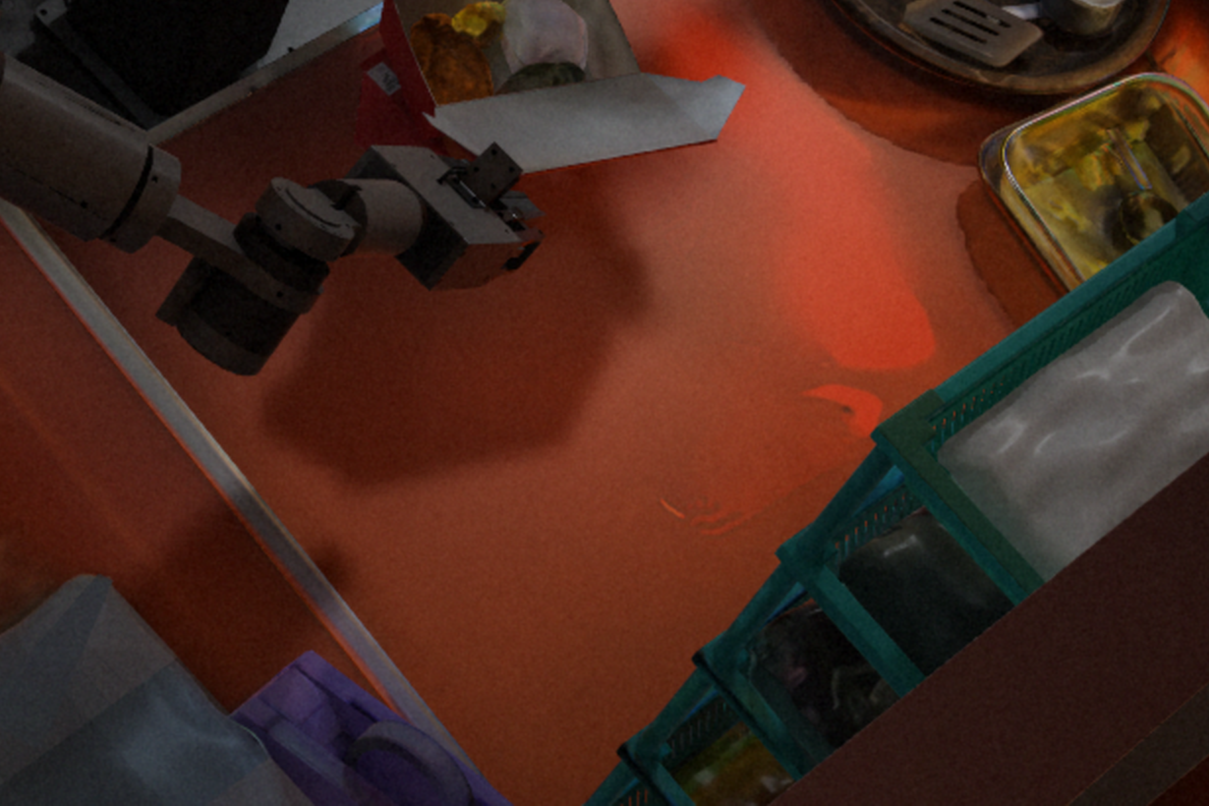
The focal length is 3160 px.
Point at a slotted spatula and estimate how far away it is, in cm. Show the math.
Location: (1009, 40)
Edges: (919, 0), (1021, 51)
Span in pixels = √((1021 − 919)² + (51 − 0)²) = 114 px
True span ≈ 9.7 cm
Depth = focal length × true span ÷ span in pixels = 3160 × 9.7 ÷ 114 = 268.9 cm
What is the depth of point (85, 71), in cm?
278.6
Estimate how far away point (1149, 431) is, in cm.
167.5
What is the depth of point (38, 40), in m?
2.795
